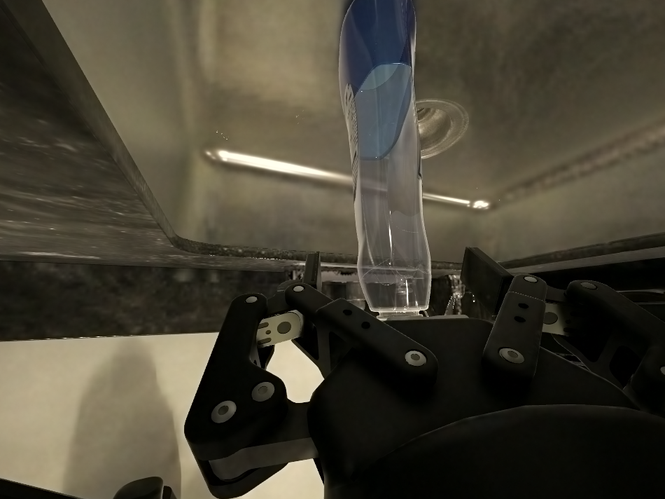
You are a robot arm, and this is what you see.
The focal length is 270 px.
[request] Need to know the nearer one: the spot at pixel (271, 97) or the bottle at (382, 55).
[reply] the bottle at (382, 55)
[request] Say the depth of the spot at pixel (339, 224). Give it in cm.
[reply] about 41.0 cm
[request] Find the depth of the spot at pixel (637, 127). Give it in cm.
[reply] about 32.0 cm
